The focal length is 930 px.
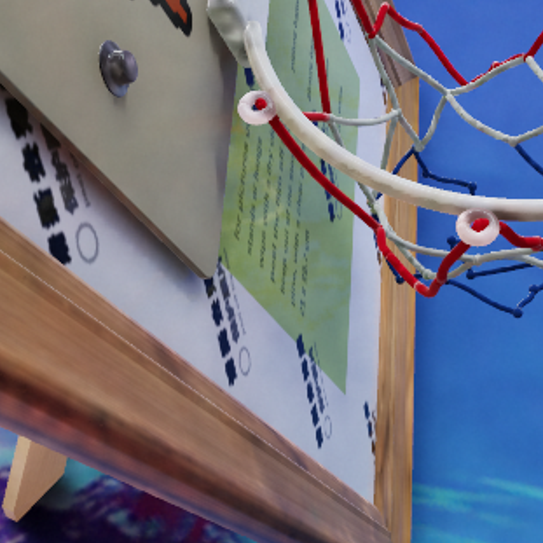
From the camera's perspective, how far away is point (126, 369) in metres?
0.186

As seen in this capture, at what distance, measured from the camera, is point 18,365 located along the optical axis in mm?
148

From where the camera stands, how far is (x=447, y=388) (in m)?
0.418

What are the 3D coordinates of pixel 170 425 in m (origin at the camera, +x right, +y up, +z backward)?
(-0.021, -0.033, -0.198)

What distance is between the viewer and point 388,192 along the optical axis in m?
0.216

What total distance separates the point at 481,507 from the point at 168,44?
0.261m

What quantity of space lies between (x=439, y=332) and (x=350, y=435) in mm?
106

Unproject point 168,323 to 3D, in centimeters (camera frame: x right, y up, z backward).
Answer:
(-2.3, -1.2, -21.6)

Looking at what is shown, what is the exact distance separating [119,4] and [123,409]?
8.4cm

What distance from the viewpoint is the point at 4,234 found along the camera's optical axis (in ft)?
0.519

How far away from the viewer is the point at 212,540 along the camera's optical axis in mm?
392

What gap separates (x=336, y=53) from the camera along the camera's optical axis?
369 millimetres

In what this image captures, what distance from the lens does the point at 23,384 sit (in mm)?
149

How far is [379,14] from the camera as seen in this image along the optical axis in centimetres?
31.5

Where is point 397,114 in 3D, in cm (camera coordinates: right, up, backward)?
(4.4, 5.3, -32.3)
